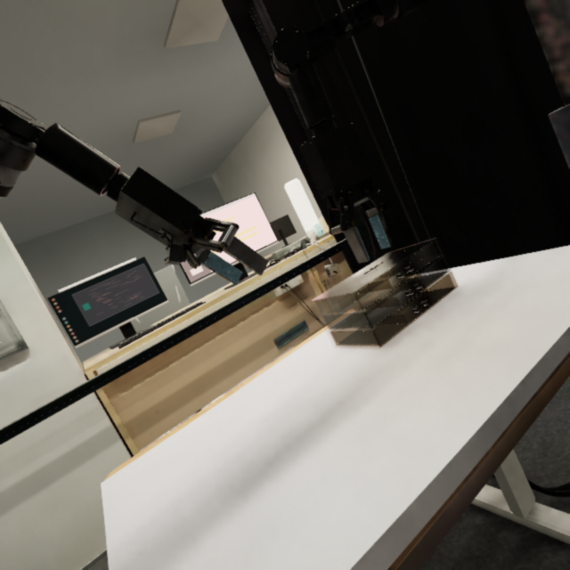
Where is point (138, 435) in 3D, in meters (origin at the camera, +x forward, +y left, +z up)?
(1.609, 0.616, -0.635)

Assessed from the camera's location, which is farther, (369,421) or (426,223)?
(426,223)

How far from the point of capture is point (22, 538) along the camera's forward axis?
135.7 cm

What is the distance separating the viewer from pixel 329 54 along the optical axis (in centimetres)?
196.3

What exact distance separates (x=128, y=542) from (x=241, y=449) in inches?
6.27

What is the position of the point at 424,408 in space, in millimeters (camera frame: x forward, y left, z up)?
(405, -148, -131)

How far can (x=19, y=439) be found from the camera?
1387 millimetres

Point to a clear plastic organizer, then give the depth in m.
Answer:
[412,287], 0.663 m

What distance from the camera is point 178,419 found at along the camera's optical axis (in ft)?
5.555

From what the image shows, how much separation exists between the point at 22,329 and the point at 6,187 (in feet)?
3.897

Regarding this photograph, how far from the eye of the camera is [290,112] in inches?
72.79

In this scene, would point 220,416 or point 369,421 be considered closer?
point 369,421

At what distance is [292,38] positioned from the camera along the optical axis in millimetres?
596

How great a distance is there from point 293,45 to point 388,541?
0.647 m

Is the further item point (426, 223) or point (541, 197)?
point (426, 223)

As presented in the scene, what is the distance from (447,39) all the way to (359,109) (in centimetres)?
60.5

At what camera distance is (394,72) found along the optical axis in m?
1.664

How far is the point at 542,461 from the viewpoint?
103.4cm
